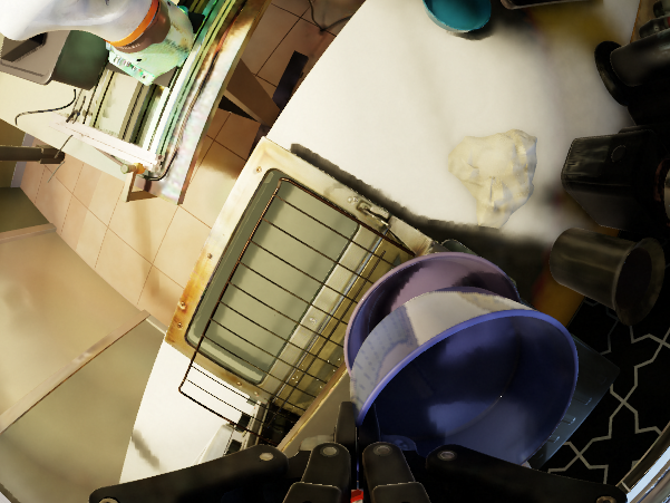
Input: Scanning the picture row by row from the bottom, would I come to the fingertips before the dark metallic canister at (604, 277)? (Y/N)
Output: Y
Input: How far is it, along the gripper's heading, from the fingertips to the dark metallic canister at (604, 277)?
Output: 22.0 centimeters
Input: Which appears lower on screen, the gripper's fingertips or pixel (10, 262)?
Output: the gripper's fingertips
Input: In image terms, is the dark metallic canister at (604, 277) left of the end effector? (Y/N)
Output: N
